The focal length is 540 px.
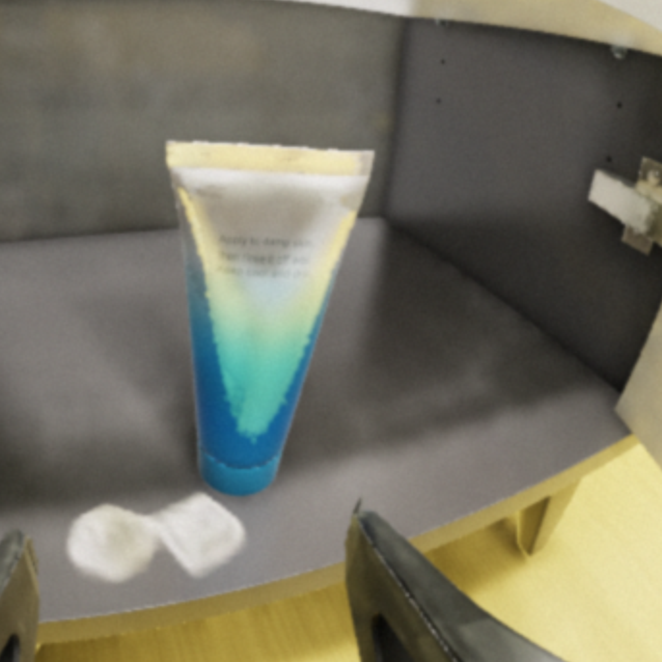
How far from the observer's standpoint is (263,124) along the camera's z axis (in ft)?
1.29

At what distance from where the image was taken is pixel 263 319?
0.507 ft

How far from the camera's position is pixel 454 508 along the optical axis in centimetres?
20.7

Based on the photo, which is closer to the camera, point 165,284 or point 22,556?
point 22,556

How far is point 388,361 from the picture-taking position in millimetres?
289

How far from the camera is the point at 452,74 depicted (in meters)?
0.37

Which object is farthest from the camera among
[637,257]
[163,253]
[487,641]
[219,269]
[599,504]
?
[599,504]

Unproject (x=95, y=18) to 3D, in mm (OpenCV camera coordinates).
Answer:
(-146, -210, 291)

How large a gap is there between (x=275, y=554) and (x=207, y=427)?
0.05m

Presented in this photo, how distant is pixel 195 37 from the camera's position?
332 mm

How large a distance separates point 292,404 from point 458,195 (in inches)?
10.85

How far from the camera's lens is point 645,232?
240 millimetres

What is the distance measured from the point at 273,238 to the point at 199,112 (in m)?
0.27

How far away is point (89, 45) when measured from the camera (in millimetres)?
299

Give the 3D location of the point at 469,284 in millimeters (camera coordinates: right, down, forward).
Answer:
(103, -32, 392)

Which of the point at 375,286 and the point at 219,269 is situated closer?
the point at 219,269

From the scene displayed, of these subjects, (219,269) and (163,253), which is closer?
(219,269)

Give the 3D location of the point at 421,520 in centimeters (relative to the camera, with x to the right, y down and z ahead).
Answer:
(3.7, 7.2, 19.9)

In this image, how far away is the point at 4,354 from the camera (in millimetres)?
234

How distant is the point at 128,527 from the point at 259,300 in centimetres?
9.3

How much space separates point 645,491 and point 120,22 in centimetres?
55.8

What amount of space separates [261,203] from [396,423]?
0.459 feet

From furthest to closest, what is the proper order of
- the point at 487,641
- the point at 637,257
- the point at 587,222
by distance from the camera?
the point at 587,222 → the point at 637,257 → the point at 487,641
